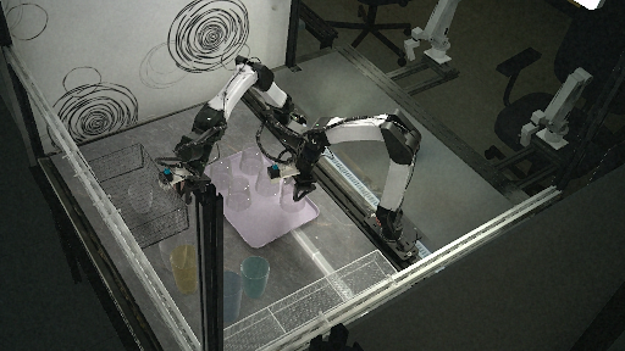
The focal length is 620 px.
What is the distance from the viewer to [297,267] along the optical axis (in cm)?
185.4

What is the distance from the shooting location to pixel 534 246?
88.3 cm

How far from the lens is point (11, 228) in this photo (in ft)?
9.13

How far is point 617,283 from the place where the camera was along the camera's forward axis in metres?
1.54

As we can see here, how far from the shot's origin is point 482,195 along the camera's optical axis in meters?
2.13

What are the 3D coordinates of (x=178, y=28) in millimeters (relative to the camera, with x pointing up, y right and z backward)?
(502, -456, -2126)

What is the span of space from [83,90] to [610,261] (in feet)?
5.40

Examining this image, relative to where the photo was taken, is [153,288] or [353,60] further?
[353,60]

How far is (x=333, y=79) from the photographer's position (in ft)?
8.23

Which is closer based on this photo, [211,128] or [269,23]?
[211,128]

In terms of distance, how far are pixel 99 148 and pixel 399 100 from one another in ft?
3.75

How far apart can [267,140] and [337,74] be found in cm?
49.4

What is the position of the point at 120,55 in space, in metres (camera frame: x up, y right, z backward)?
(0.397, -0.636, -2.058)

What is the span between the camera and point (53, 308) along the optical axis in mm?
2525

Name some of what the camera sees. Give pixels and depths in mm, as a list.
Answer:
- clear glass (234, 193): 1930 mm
- teal glass (254, 276): 1782 mm

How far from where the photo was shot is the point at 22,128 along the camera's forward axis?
6.634 feet

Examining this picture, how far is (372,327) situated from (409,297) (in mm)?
54

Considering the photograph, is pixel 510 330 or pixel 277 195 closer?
pixel 510 330
